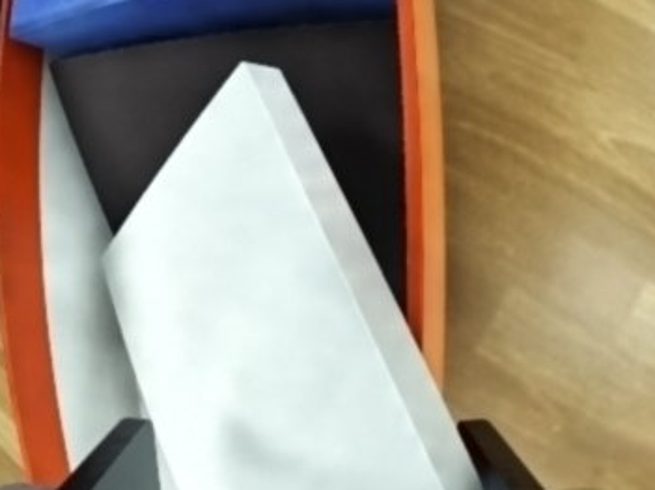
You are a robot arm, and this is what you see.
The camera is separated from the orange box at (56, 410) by 13.2 cm.
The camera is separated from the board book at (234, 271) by 10.4 cm.
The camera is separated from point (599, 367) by 16.5 cm.
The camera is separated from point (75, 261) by 14.3 cm.
